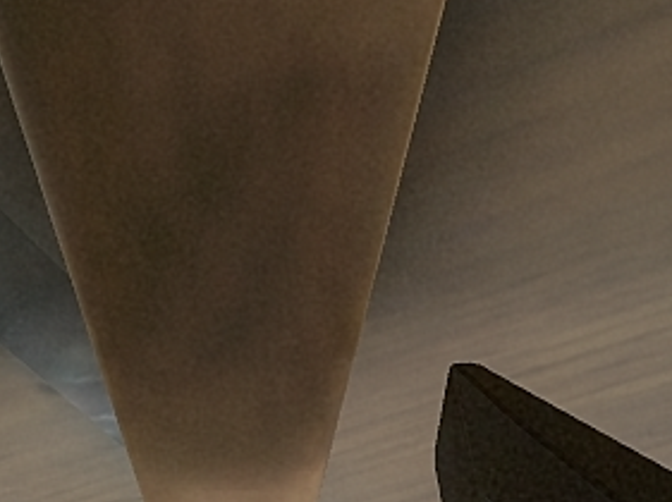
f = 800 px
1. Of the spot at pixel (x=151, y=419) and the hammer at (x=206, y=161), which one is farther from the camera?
The spot at pixel (x=151, y=419)
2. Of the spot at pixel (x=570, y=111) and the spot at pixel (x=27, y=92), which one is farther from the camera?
The spot at pixel (x=570, y=111)
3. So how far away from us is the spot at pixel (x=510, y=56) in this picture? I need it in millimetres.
82 millimetres
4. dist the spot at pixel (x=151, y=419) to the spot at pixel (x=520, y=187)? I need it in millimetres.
49 millimetres
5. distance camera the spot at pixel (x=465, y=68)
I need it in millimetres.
81 millimetres
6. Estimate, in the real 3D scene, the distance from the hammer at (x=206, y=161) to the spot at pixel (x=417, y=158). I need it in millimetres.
41 millimetres
